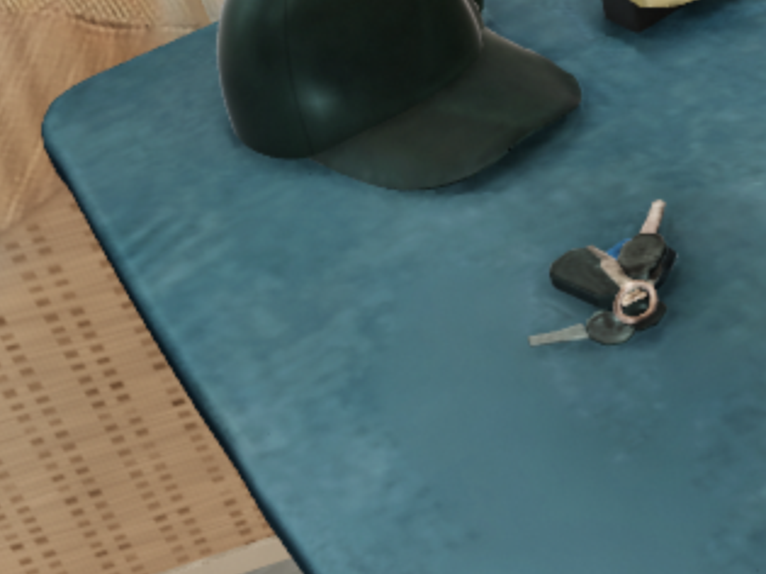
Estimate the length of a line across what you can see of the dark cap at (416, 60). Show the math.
Real size ≈ 24.0 cm
Endpoints: (221, 7), (578, 105)
Size in pixels = √((578 − 221)² + (105 − 7)²) = 370 px
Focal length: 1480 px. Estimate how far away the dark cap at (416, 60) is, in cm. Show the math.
Distance from the camera = focal length × real size / size in pixels = 1480 × 24.0 / 370 = 96.0 cm
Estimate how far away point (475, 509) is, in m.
0.707
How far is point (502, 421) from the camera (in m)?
0.751
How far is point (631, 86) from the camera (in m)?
0.975
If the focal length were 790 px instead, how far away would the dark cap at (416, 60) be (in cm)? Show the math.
Distance from the camera = focal length × real size / size in pixels = 790 × 24.0 / 370 = 51.2 cm
